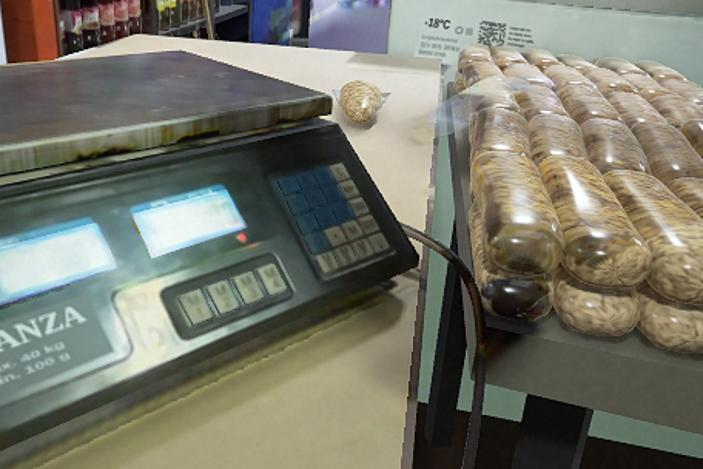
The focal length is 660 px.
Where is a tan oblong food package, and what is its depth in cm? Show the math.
Pixel: (517, 196)
Edge pixels: (482, 219), (553, 206)
Apparent size = sqrt((553 - 482)**2 + (219 - 206)**2) = 72 px
True size ~ 4.6 cm
Distance from the camera = focal length * true size / apparent size = 660 * 4.6 / 72 = 42.2 cm
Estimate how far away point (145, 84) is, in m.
0.403
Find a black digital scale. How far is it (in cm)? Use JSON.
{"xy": [190, 241], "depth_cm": 31.5}
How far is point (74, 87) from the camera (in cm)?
38.6
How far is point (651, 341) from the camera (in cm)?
37.6
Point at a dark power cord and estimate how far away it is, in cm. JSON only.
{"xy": [461, 269], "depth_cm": 38.8}
